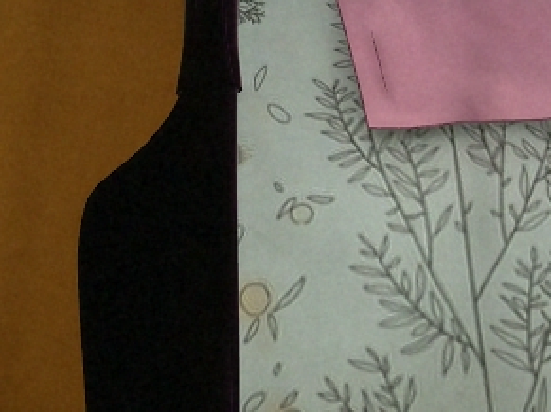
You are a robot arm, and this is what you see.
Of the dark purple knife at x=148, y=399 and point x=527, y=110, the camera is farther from point x=527, y=110.
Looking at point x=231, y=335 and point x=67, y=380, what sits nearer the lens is point x=231, y=335.
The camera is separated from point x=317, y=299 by 10.3 in.
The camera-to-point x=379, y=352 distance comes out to 10.1 in.
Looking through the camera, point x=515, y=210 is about 10.6 in away.
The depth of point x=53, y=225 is 10.5 in.
